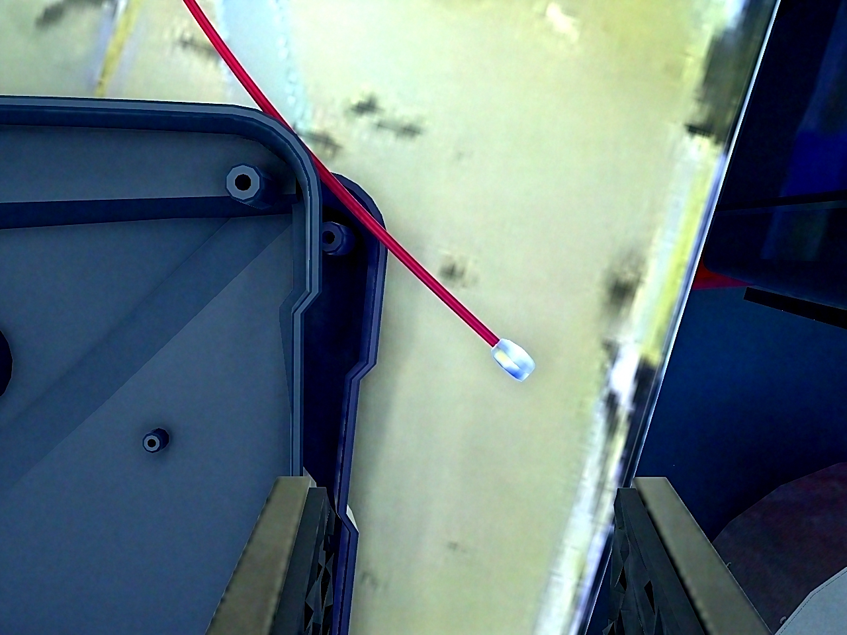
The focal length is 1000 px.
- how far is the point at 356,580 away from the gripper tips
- 14.6 centimetres.
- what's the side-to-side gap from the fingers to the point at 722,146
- Right: 7.0 centimetres.
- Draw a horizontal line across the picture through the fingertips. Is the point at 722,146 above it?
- Yes.
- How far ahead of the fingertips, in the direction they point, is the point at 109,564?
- 8.4 centimetres.
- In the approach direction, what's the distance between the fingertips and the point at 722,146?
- 14.7 centimetres.
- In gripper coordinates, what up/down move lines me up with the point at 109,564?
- Down: 4.6 centimetres.
